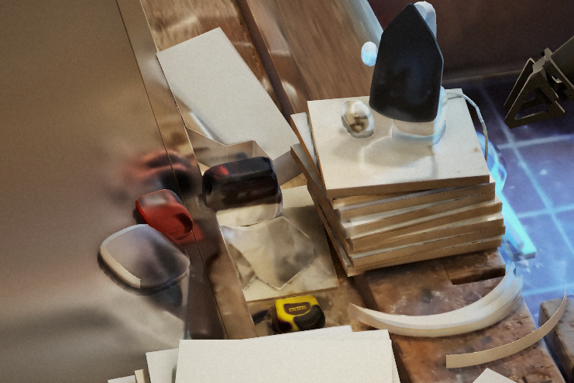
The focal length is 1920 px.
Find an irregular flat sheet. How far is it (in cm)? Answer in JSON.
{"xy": [278, 256], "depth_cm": 314.8}
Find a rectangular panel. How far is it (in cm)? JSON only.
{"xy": [302, 131], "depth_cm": 314.4}
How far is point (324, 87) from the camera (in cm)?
347.1
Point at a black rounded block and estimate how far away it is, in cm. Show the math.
Position in the image: (249, 191)
Opposite edges: (203, 200), (279, 185)
Size in pixels = √((279 − 203)² + (200 − 185)²) = 77 px
Real size ≈ 12.9 cm
Depth = focal length × real size / size in pixels = 1920 × 12.9 / 77 = 321.7 cm
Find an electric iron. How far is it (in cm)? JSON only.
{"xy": [424, 98], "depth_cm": 300.4}
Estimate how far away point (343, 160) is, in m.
3.051
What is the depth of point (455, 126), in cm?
312.6
